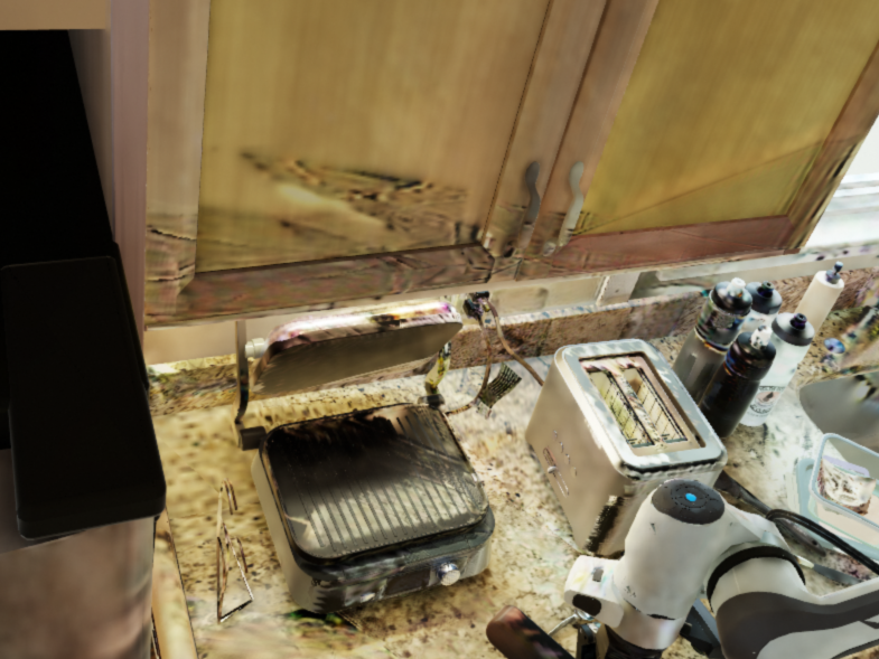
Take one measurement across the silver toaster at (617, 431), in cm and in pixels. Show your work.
Real span ≈ 24.9 cm
Opposite edges: (548, 478), (684, 386)
Span in pixels = sqrt((684 - 548)^2 + (478 - 386)^2) = 164 px
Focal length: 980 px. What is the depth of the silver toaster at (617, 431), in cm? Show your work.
Depth = focal length * real span / span in pixels = 980 * 24.9 / 164 = 148.8 cm
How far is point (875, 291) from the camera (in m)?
2.006
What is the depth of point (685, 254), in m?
1.191
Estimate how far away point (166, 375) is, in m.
1.456
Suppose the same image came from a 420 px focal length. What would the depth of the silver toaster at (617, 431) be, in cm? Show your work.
Depth = focal length * real span / span in pixels = 420 * 24.9 / 164 = 63.8 cm
